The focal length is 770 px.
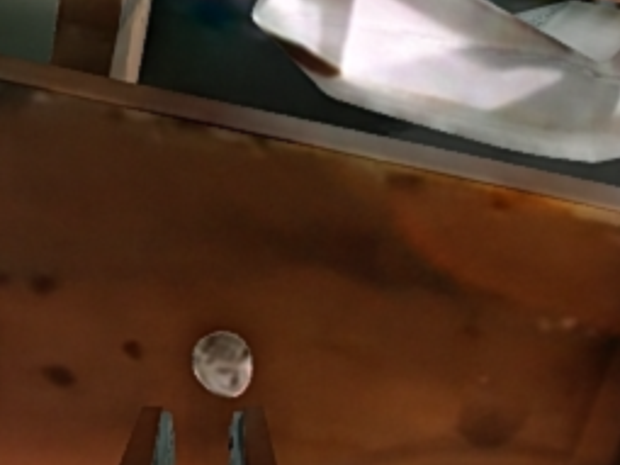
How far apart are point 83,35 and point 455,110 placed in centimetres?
11.7

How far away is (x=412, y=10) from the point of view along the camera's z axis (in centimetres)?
23.8

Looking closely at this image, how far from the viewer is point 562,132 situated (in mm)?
249

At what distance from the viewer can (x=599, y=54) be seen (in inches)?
10.27

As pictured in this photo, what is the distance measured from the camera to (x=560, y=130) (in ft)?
0.81

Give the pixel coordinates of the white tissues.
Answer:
(487, 66)

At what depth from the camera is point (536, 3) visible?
30.0cm

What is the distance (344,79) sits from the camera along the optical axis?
24.4 cm

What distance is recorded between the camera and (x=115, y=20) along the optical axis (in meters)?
0.20

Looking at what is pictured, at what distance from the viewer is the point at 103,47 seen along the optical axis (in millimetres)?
207

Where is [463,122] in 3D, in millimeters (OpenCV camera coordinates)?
(48, -35, 245)

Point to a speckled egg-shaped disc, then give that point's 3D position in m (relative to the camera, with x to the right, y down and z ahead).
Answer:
(232, 356), at (-0.019, 0.029, 0.184)

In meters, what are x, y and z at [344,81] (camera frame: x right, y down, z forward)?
(0.011, -0.049, 0.244)
